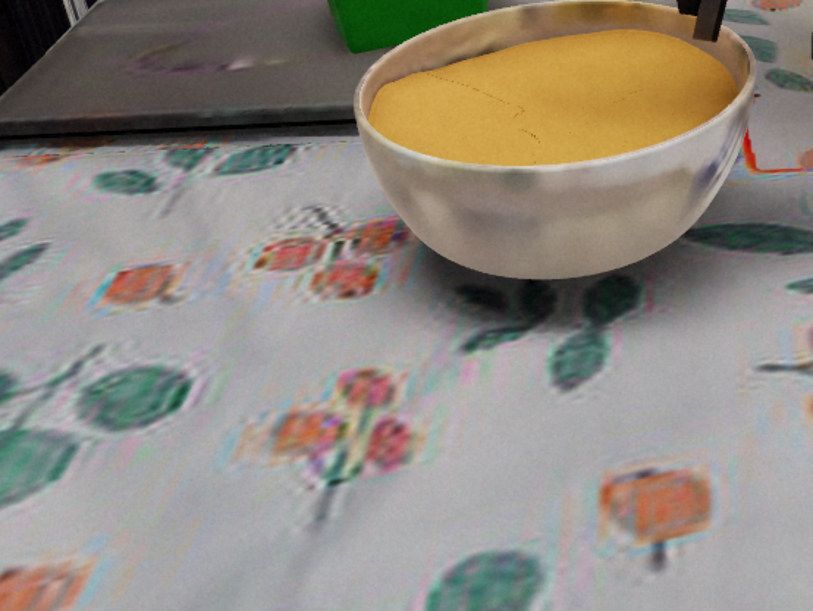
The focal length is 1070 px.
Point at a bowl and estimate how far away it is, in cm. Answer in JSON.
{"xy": [612, 191], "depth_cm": 28.1}
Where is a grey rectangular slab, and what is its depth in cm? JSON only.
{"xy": [159, 65], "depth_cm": 49.4}
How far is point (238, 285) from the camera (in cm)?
35.9
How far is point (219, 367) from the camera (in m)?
0.32
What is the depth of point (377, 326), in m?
0.33
